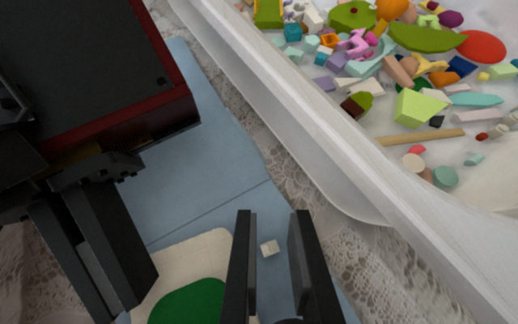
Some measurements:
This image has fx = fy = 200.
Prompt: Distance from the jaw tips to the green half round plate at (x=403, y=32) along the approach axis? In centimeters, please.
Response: Looks like 15.8 centimeters.

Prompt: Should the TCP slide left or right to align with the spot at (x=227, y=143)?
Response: It's left for the spot at (x=227, y=143).

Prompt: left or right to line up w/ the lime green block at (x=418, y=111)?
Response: Pretty sure it's right.

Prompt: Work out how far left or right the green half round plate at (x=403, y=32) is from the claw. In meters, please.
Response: Roughly 0.132 meters to the right.

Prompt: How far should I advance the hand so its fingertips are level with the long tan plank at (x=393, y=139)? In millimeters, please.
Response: 73 millimeters ahead.

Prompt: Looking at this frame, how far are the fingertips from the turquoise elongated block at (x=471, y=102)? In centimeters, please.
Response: Around 21.1 centimeters to the turquoise elongated block at (x=471, y=102).

